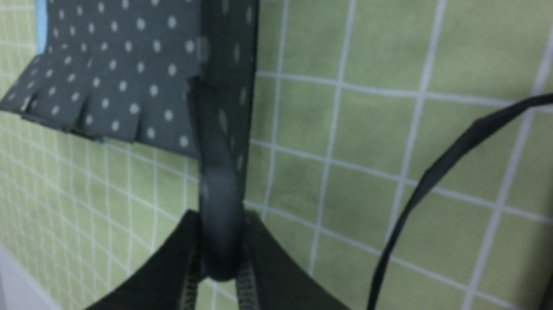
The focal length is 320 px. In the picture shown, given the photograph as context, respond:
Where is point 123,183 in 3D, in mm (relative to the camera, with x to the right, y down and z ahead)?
(-165, 31, 314)

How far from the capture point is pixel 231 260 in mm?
103

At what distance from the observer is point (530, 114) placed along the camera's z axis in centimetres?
16.1

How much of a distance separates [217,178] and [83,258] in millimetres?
412

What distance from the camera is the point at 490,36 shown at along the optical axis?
157 millimetres

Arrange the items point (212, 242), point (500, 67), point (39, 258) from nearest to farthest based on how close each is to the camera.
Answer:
point (212, 242) → point (500, 67) → point (39, 258)

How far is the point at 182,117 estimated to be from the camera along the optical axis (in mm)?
235

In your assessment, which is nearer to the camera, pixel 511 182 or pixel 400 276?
pixel 511 182

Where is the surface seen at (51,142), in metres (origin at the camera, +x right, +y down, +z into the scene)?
(-0.303, -0.016, 0.371)

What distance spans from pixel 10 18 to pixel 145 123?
303 millimetres

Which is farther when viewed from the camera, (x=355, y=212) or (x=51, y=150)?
(x=51, y=150)

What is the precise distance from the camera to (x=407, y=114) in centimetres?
18.0

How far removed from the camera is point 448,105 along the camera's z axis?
0.563 ft

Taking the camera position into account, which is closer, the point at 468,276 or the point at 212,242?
the point at 212,242

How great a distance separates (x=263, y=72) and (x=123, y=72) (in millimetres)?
135

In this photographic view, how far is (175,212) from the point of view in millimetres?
286

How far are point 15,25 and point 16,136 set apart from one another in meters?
0.175

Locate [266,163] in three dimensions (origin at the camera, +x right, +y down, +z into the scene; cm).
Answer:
(-1.1, 0.5, 22.6)

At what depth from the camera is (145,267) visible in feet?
0.241

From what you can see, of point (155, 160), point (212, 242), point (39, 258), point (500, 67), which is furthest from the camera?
point (39, 258)

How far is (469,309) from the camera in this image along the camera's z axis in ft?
0.645

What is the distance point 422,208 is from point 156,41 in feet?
0.693

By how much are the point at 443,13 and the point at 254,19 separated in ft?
0.283
